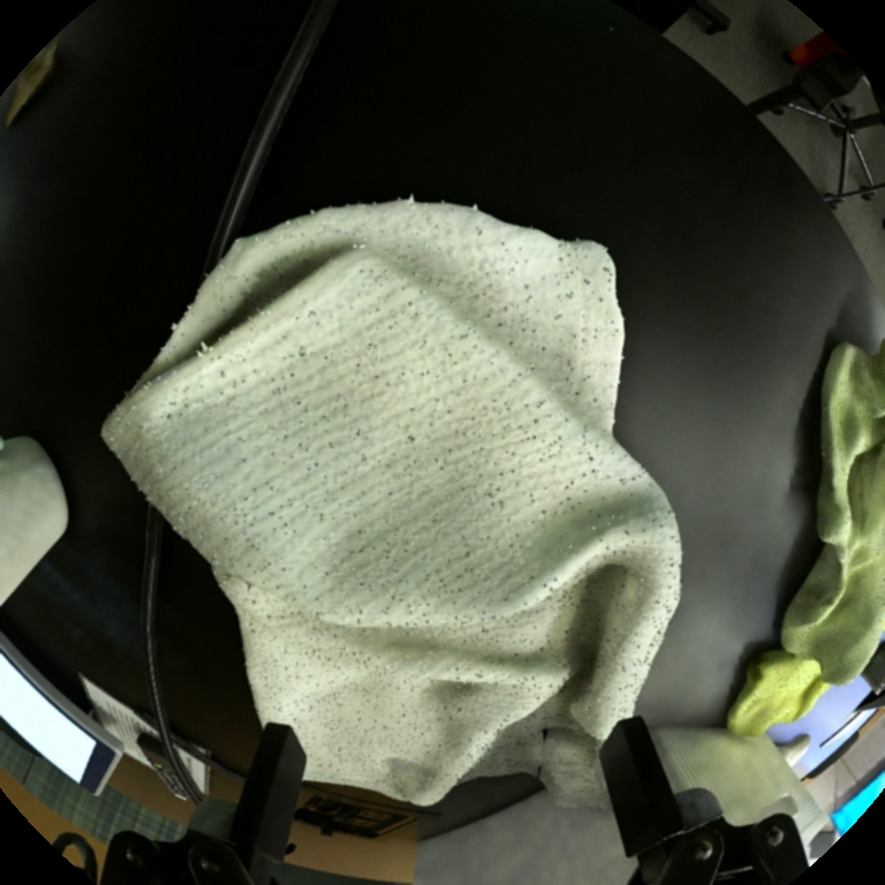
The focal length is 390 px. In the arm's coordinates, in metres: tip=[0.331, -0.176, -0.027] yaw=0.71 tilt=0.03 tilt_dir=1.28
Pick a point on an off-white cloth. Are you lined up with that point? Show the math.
Off-white cloth: at (443, 440)
Going straight down, the gripper lands at: (449, 618)
Gap right in the picture ≈ -0.002 m
Gap up in the picture ≈ 0.066 m
Picture right, in the arm's axes = (cos(yaw), sin(yaw)) = (cos(0.71), sin(0.71)) = (0.758, 0.652)
Picture up, in the arm's axes = (-sin(yaw), cos(yaw)) = (-0.652, 0.758)
Move = gap right × picture right + gap up × picture up = -0.002 × (0.758, 0.652) + 0.066 × (-0.652, 0.758) = (-0.045, 0.049) m
Goal = tip + move = (0.331, -0.176) + (-0.045, 0.049) = (0.286, -0.127) m
Distance to move = √((-0.045)² + 0.049²) = 0.067 m
Lined up (within 0.02 m)? 0.067 ≥ 0.02, so no
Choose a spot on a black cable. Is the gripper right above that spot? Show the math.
Black cable: at (234, 216)
Going straight down, the gripper lands at: (449, 618)
Gap right in the picture ≈ -0.065 m
Gap up in the picture ≈ 0.139 m
Picture right, in the arm's axes = (cos(yaw), sin(yaw)) = (cos(0.71), sin(0.71)) = (0.758, 0.652)
Picture up, in the arm's axes = (-sin(yaw), cos(yaw)) = (-0.652, 0.758)
Move = gap right × picture right + gap up × picture up = -0.065 × (0.758, 0.652) + 0.139 × (-0.652, 0.758) = (-0.140, 0.063) m
Goal = tip + move = (0.331, -0.176) + (-0.140, 0.063) = (0.191, -0.113) m
Distance to move = √((-0.140)² + 0.063²) = 0.154 m
Lined up (within 0.02 m)? 0.154 ≥ 0.02, so no
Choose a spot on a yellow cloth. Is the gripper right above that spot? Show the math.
Yellow cloth: at (779, 685)
Going straight down, the gripper lands at: (449, 618)
Gap right in the picture ≈ 0.251 m
Gap up in the picture ≈ -0.125 m
Picture right, in the arm's axes = (cos(yaw), sin(yaw)) = (cos(0.71), sin(0.71)) = (0.758, 0.652)
Picture up, in the arm's axes = (-sin(yaw), cos(yaw)) = (-0.652, 0.758)
Move = gap right × picture right + gap up × picture up = 0.251 × (0.758, 0.652) + (-0.125) × (-0.652, 0.758) = (0.272, 0.069) m
Goal = tip + move = (0.331, -0.176) + (0.272, 0.069) = (0.603, -0.107) m
Distance to move = √(0.272² + 0.069²) = 0.281 m
Lined up (within 0.02 m)? 0.281 ≥ 0.02, so no
